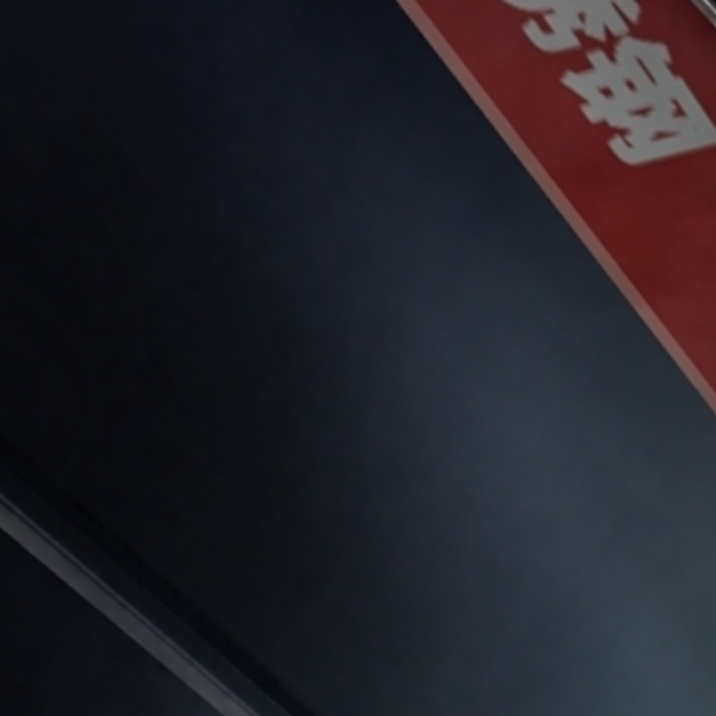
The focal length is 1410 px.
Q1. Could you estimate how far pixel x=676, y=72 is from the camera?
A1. 14.9 cm

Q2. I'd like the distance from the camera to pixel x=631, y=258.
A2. 17.6 cm

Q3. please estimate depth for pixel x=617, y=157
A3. 16.3 cm

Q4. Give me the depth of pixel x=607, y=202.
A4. 17.0 cm

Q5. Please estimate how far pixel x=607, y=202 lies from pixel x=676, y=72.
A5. 2.4 cm

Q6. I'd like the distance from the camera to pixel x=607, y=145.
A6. 16.2 cm

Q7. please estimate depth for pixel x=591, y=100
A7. 15.8 cm

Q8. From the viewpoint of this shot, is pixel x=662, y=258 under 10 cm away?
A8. nope

